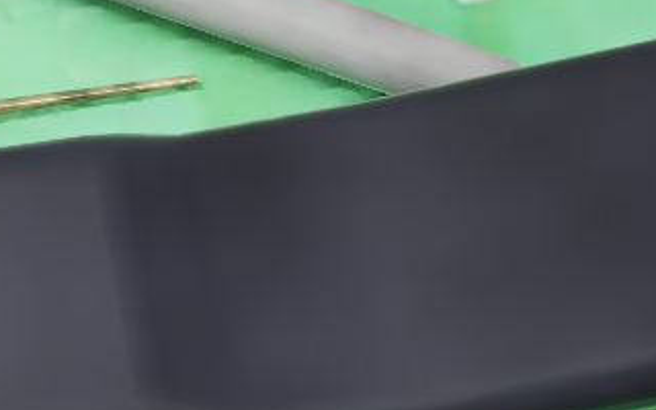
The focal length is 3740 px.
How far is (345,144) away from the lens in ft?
1.489

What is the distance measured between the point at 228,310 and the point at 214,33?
76mm

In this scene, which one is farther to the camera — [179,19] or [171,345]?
[179,19]

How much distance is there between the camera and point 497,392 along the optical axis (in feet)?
1.438

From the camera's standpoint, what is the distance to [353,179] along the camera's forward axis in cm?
45.2

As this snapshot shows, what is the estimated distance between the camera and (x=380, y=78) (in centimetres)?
50.5

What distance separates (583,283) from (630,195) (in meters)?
0.013

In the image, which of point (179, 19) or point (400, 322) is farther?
point (179, 19)

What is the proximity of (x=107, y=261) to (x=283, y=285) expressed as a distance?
2.1 centimetres

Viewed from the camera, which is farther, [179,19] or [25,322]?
[179,19]

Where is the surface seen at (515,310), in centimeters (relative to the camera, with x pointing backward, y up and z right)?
(-44.2, -1.2, 2.2)

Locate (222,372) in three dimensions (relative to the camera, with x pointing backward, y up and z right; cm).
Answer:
(-43.8, -2.0, -1.2)

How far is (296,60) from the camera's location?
50.8 centimetres

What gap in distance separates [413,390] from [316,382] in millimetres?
11

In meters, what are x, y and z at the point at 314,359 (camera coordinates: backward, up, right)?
(-0.440, -0.018, -0.002)

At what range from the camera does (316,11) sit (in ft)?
1.656

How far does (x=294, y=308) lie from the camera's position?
0.443 meters

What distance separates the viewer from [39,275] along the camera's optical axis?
0.439 meters

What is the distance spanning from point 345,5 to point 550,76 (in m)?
0.057

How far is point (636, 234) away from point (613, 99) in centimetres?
1.9

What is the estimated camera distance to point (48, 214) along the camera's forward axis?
1.451 ft
